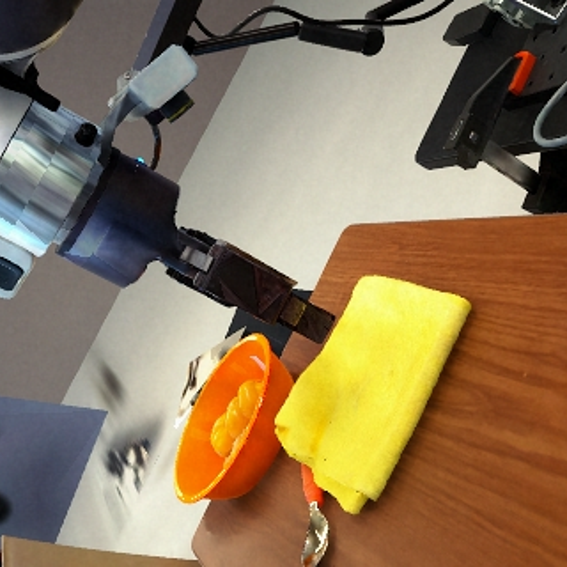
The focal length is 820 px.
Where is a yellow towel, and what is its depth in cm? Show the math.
Pixel: (380, 415)
Edges: (314, 481), (418, 285)
Span in the image = √((418 - 314)² + (481 - 285)²) = 222 px
Real span ≈ 15.6 cm
Distance = focal length · real span / span in the image = 820 · 15.6 / 222 = 57.6 cm
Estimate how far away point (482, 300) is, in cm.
53.4
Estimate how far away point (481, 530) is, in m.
0.433
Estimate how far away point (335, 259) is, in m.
0.783
